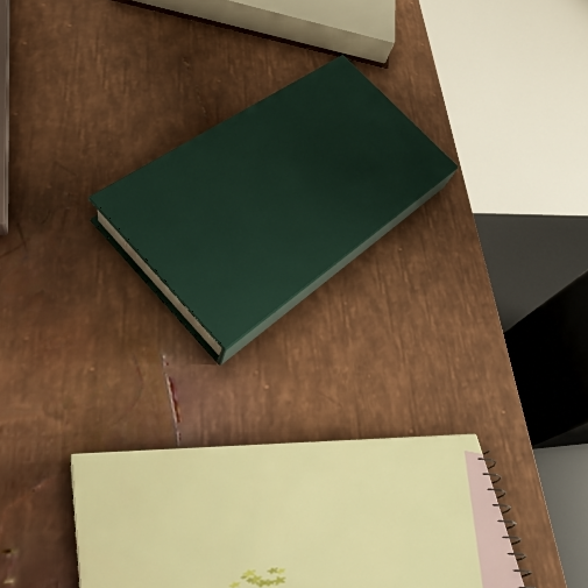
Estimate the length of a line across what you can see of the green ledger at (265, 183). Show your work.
Actual size ≈ 11.0 cm
Edge pixels: (218, 124), (336, 272)
Size in the image = √((336 - 218)² + (272 - 124)²) = 189 px
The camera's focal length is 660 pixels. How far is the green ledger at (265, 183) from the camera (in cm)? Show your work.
Depth = focal length × actual size / size in the image = 660 × 11.0 / 189 = 38.4 cm
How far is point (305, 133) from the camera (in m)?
0.394
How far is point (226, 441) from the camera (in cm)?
32.5
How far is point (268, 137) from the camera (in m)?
0.385
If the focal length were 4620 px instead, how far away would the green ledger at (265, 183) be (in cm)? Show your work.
Depth = focal length × actual size / size in the image = 4620 × 11.0 / 189 = 268.9 cm
